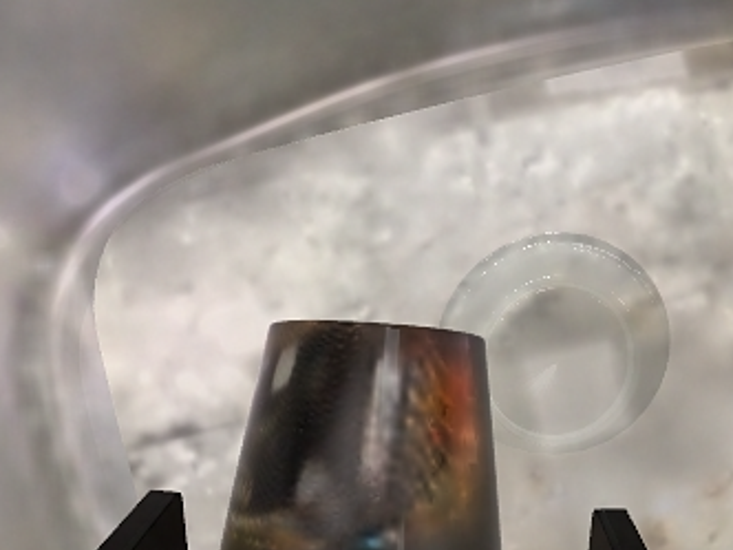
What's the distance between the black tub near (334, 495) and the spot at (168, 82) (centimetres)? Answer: around 15.5 cm
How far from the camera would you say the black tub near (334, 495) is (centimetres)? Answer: around 19.8 cm
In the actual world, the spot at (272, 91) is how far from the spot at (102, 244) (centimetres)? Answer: around 9.8 cm
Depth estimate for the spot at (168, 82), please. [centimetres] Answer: around 25.3 cm
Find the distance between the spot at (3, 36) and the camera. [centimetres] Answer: around 19.4 cm
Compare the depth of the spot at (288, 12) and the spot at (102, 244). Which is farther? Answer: the spot at (102, 244)
